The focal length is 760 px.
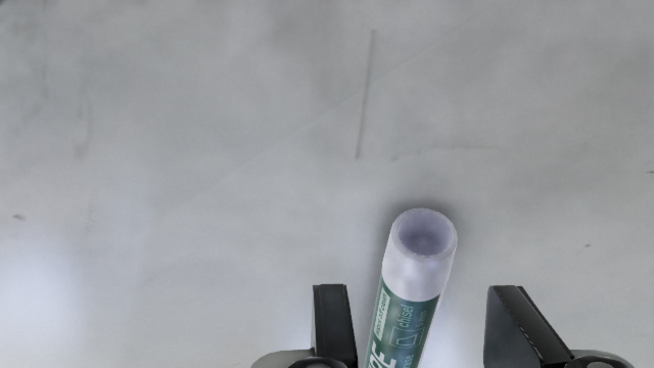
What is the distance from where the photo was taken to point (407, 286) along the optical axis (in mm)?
177

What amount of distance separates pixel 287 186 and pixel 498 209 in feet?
0.166

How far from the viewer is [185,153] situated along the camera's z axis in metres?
0.163

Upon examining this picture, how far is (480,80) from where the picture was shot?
0.147 meters

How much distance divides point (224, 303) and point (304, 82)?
8.9cm

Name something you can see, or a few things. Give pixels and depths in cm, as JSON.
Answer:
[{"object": "green marker", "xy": [410, 302], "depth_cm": 18.1}]

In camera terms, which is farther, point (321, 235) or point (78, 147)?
point (321, 235)

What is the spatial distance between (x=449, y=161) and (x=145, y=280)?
90 mm

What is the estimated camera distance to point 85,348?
23.4 cm

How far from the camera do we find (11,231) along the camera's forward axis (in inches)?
7.26

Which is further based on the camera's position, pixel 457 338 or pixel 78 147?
pixel 457 338

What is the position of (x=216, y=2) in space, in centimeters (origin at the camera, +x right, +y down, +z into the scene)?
(-1.9, -3.1, 13.2)

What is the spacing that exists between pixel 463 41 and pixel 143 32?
0.058 meters

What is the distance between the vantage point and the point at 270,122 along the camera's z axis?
0.510 ft

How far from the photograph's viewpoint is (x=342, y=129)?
0.157 m

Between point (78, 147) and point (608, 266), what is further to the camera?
point (608, 266)

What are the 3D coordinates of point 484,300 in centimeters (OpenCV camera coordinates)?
(4.5, 3.3, 21.4)

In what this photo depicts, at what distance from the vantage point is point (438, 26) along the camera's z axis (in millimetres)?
136
